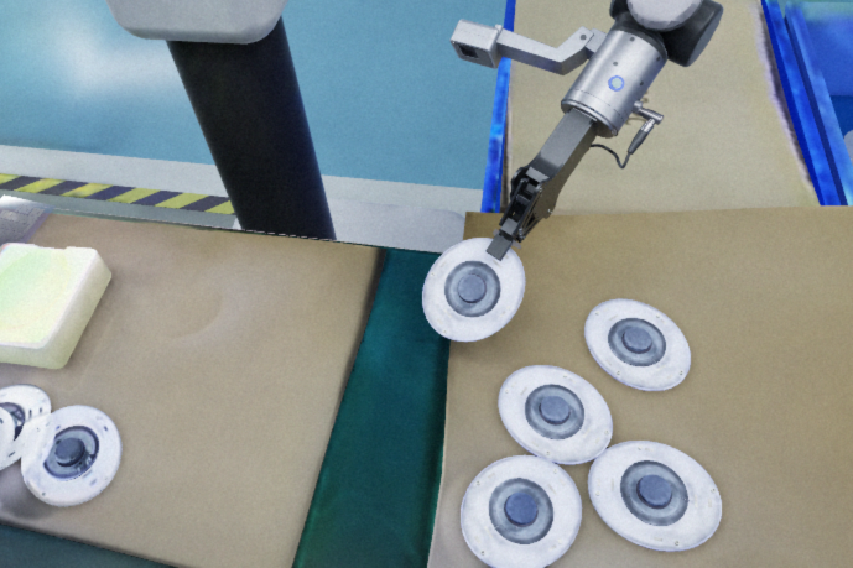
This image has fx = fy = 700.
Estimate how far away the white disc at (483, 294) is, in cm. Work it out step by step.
Physical size ≈ 8.5 cm
Edge pixels: (430, 268), (516, 311)
Size in the image = √((516 − 430)² + (311 − 268)²) = 96 px
Depth = focal length × physical size / size in the image = 700 × 8.5 / 96 = 62.0 cm
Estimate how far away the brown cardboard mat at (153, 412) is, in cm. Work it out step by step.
Physical size ≈ 33.5 cm
Edge pixels: (120, 553), (198, 230)
Size in the image = √((198 − 120)² + (553 − 230)²) = 332 px
Depth = focal length × physical size / size in the image = 700 × 33.5 / 332 = 70.6 cm
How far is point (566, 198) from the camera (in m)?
0.830
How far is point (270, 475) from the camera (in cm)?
59.9
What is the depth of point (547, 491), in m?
0.559
